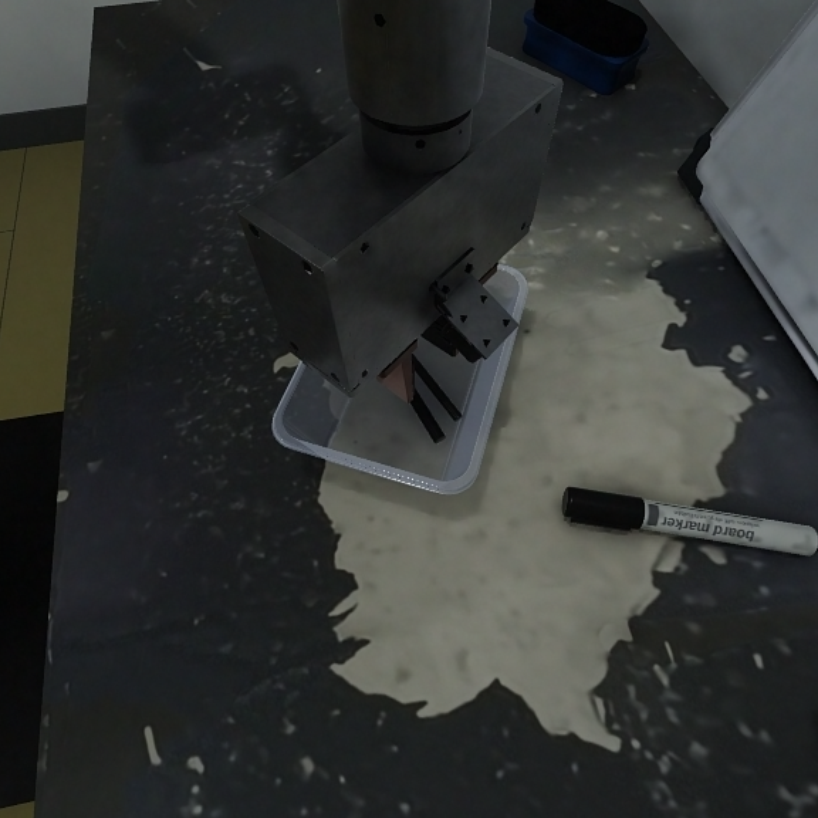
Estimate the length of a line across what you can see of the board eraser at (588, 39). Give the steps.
Physical span ≈ 12.4 cm
Endpoints: (529, 10), (637, 64)
Span in pixels = √((637 − 529)² + (64 − 10)²) = 121 px
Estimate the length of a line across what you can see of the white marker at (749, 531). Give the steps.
Physical span ≈ 9.9 cm
Endpoints: (645, 514), (817, 542)
Span in pixels = √((817 − 645)² + (542 − 514)²) = 174 px
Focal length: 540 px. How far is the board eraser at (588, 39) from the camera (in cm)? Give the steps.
Distance from the camera = focal length × physical span / span in pixels = 540 × 12.4 / 121 = 55.3 cm
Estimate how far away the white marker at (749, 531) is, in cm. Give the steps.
Distance from the camera = focal length × physical span / span in pixels = 540 × 9.9 / 174 = 30.7 cm
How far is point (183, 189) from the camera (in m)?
0.47
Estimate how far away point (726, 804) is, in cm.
26.6
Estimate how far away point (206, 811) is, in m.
0.26
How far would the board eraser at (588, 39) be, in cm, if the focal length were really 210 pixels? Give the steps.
Distance from the camera = focal length × physical span / span in pixels = 210 × 12.4 / 121 = 21.5 cm
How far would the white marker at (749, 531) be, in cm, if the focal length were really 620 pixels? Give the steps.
Distance from the camera = focal length × physical span / span in pixels = 620 × 9.9 / 174 = 35.3 cm
